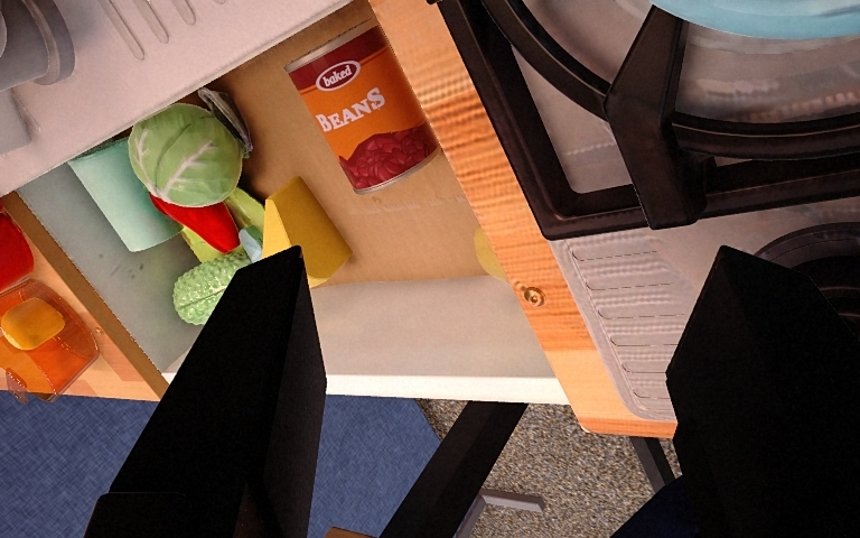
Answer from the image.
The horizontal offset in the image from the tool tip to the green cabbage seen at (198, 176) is 13.6 cm to the left.
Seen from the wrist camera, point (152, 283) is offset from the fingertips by 20.1 cm to the left.
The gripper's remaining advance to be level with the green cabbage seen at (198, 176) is 22.3 cm.
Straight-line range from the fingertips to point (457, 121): 9.8 cm.
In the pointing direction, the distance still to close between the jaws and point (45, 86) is 19.2 cm.
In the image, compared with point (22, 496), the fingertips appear higher.
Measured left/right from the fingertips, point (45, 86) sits 17.6 cm to the left.
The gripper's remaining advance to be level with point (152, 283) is 24.7 cm.
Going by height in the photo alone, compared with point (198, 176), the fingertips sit lower.
